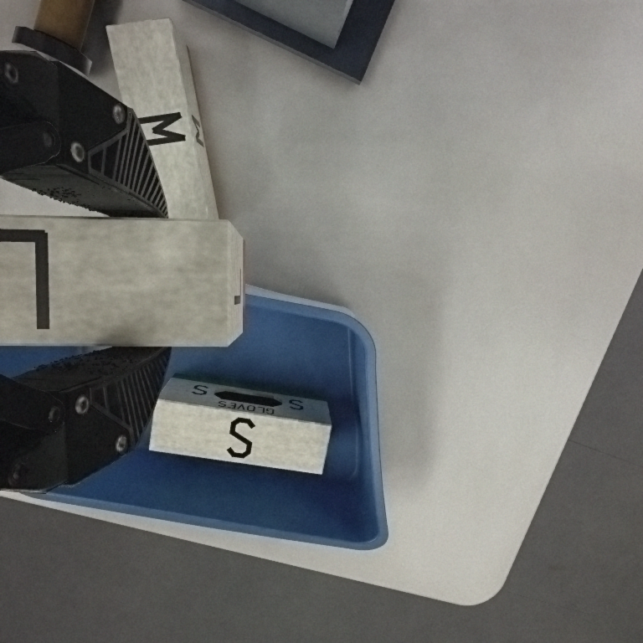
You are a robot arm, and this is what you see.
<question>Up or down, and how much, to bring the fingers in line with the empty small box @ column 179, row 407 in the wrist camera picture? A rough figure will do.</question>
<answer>0.09 meters down</answer>
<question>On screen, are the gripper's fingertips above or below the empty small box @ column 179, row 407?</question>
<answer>above</answer>
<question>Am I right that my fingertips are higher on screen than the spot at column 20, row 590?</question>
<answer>yes</answer>
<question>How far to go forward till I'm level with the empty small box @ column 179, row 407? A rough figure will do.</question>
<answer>0.17 meters</answer>
